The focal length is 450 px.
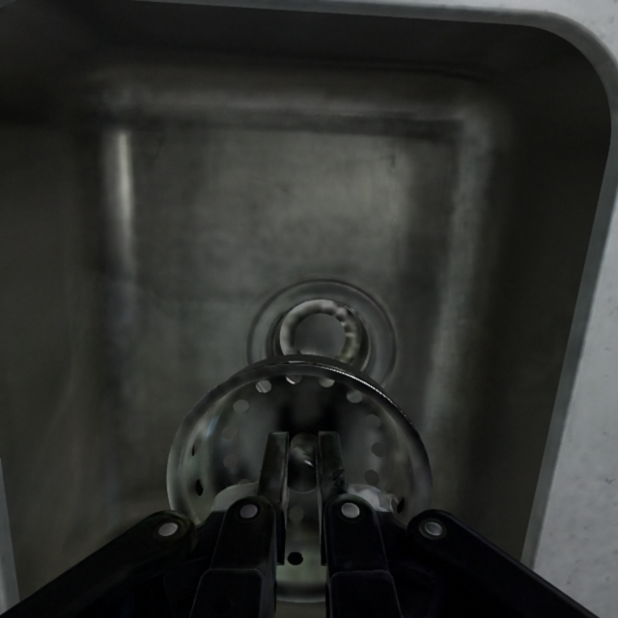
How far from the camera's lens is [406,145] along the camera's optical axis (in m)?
0.31

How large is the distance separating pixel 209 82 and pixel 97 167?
95 mm

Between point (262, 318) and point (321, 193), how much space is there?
0.10 meters

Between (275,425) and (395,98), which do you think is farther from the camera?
(395,98)

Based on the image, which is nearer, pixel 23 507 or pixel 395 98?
pixel 23 507

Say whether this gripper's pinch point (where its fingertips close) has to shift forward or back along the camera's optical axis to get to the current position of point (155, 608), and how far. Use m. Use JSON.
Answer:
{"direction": "back", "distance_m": 0.051}

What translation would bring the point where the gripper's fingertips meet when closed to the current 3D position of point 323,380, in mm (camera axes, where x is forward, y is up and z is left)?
(239, -14, -15)

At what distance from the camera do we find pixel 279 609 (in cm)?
35.7

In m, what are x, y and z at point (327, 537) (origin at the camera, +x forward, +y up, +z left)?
(0.100, -0.051, -0.004)

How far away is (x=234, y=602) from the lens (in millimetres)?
78

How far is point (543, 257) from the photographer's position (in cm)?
24.8

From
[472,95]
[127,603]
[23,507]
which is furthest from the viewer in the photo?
[472,95]

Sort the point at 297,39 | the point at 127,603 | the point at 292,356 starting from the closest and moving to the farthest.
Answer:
the point at 127,603 → the point at 292,356 → the point at 297,39

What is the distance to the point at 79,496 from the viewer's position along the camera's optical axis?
32.7 cm

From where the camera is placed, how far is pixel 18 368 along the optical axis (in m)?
0.25

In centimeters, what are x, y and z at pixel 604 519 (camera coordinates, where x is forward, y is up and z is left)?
(21.5, -10.2, -14.2)

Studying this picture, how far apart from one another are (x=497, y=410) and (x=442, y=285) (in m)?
0.10

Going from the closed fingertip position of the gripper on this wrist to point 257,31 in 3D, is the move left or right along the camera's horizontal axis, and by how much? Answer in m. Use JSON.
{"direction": "left", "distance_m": 0.024}

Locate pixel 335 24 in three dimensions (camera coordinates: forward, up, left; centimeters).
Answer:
(20.7, 13.2, -1.2)

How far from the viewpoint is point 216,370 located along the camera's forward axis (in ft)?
1.18

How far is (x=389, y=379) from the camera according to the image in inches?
14.19

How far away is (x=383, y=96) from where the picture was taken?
0.965 feet

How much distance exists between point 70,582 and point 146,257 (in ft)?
0.89

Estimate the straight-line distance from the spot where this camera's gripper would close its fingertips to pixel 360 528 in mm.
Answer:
53

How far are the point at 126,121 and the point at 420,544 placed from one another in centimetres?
31.3

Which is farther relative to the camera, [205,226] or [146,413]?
[146,413]

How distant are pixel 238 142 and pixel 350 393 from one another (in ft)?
0.69
